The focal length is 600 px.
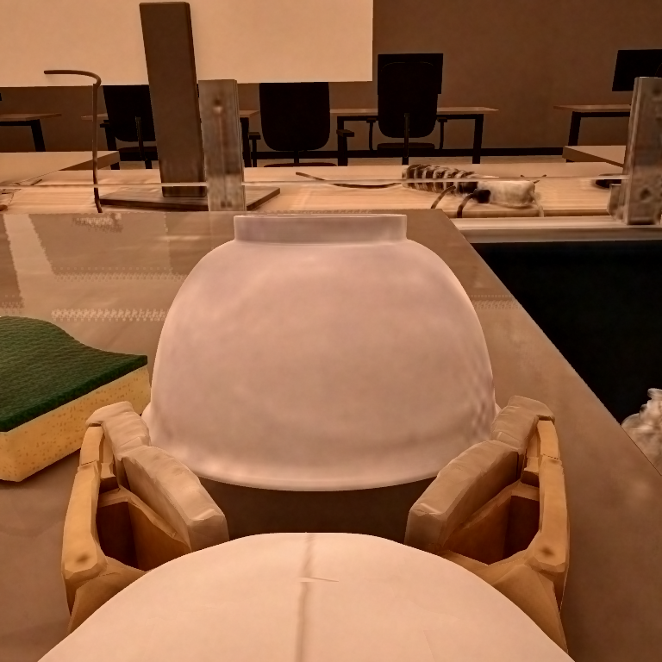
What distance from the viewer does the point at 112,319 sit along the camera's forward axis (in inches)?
15.78

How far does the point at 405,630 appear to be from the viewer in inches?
3.05

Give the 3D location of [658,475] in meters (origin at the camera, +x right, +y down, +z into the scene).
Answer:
(0.128, 0.056, 0.236)

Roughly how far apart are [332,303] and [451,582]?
87 mm

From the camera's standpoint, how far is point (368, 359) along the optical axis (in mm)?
161

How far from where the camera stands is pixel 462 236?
0.595 m

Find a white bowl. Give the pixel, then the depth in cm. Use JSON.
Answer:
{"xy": [336, 365], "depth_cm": 15.9}

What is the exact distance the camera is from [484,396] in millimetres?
184

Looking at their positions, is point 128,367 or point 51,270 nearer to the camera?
point 128,367

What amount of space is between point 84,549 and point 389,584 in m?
0.063

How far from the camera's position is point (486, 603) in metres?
0.088

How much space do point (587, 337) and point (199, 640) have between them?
0.920 metres

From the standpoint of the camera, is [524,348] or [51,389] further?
[524,348]

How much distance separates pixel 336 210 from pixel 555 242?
0.336 m

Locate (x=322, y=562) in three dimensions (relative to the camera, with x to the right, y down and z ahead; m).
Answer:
(-0.001, 0.035, 0.092)

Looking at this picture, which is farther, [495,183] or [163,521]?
[495,183]

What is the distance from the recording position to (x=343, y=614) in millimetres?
80

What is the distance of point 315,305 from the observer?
0.163 m
